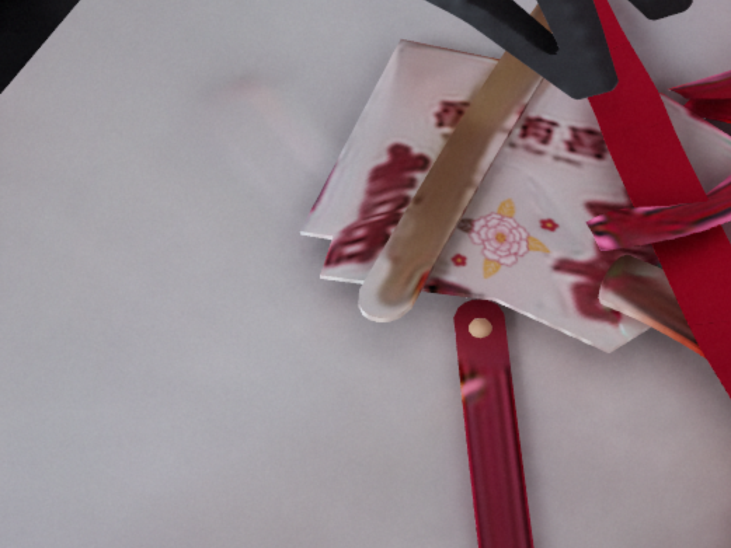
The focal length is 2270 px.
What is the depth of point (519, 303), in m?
0.588
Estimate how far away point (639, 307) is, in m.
0.585
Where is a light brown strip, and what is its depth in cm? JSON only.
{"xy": [469, 143], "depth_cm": 63.3}
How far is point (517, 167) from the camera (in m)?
0.630
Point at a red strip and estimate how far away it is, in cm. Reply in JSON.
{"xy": [716, 286], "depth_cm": 59.2}
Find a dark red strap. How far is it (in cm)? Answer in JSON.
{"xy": [486, 346], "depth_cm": 59.8}
